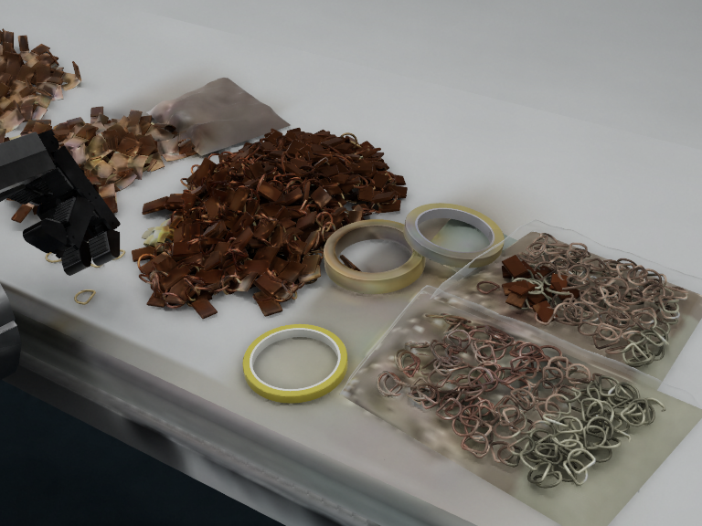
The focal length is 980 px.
the depth at the greyish-brown bag at <213, 111>, in inches? Reply in plain English.
Maybe 47.0 inches.
How far does the spot at pixel <390, 521> sit from the greyish-brown bag at <213, 111>, in inches? Reply in plain English.
approx 24.4 inches
camera to the spot at pixel <580, 218> distance pls
Use inches. Reply in plain English.
The depth is 39.7 inches.
